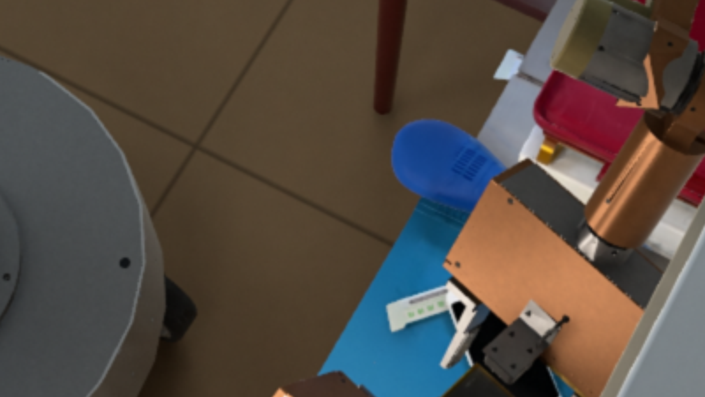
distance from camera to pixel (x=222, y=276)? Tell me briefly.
The camera is 2.17 m from pixel (x=222, y=276).
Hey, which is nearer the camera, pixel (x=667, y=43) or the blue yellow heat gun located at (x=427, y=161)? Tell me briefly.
Pretty sure it's pixel (x=667, y=43).
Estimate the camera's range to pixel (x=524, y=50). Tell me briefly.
Maybe 2.27 m.
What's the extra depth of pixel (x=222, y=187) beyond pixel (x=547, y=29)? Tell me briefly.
It's 0.78 m deeper.
